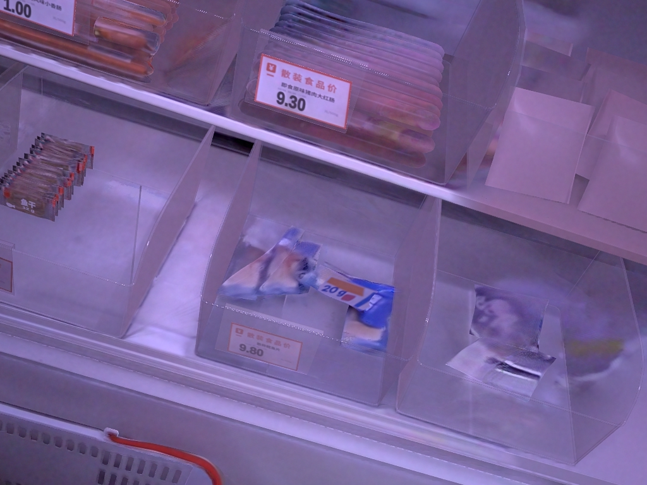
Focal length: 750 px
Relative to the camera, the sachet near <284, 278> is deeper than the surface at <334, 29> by 14.9 centimetres.
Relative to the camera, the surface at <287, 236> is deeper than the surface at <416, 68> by 23.9 centimetres.
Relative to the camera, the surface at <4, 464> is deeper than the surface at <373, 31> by 16.6 centimetres.
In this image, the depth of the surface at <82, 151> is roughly 101.7 centimetres.
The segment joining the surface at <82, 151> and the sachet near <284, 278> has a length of 33.0 centimetres.
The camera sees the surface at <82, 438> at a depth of 94.9 centimetres.
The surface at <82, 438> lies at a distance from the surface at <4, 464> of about 13.4 centimetres.
